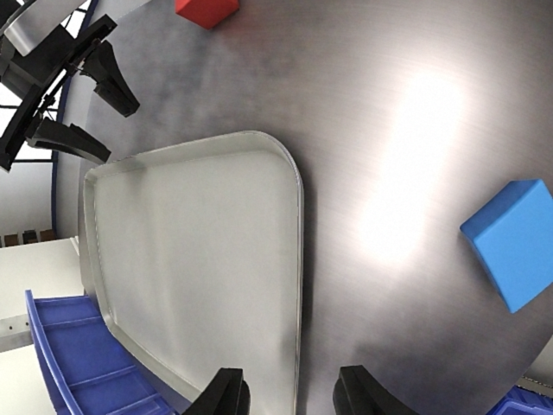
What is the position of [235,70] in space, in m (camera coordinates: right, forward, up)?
(-0.030, 0.164, 0.098)

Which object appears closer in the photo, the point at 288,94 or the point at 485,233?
the point at 485,233

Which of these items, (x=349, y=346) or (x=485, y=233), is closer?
(x=485, y=233)

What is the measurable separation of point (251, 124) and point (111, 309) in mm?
367

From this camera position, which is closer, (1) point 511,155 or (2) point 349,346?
(1) point 511,155

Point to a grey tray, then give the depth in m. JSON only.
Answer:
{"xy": [219, 240], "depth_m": 0.177}

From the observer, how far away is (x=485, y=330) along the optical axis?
92mm

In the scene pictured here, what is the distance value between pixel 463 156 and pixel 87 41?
0.29 m

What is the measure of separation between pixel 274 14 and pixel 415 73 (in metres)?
0.11

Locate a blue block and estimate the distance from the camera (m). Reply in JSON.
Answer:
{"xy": [518, 248], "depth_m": 0.061}

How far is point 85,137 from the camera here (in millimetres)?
162

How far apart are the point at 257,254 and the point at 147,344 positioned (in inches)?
9.44

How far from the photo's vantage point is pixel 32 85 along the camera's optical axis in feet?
0.35

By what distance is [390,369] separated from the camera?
0.396 feet

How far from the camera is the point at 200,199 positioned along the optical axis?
0.605ft

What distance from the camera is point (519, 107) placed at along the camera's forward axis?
3.03 inches

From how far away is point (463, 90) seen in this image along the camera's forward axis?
93mm

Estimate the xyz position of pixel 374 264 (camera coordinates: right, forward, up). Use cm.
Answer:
(5.2, 12.5, -3.0)

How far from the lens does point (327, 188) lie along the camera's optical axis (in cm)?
13.6
